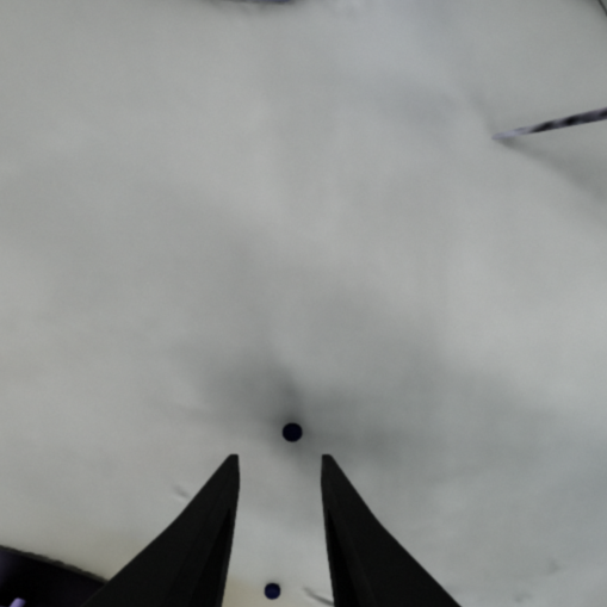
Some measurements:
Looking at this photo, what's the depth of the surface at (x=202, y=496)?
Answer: approx. 2.5 inches
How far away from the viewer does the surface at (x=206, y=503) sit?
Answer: approx. 2.4 inches
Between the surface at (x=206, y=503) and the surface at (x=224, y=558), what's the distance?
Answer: approx. 1.0 inches
